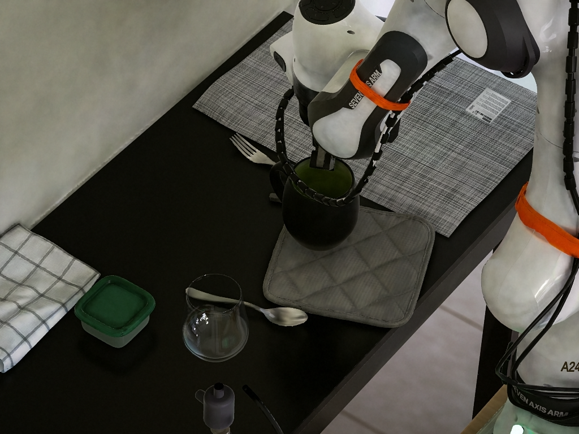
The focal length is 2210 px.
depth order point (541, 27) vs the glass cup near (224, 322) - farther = the glass cup near (224, 322)
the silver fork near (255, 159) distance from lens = 10.4 ft
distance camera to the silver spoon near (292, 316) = 9.7 ft
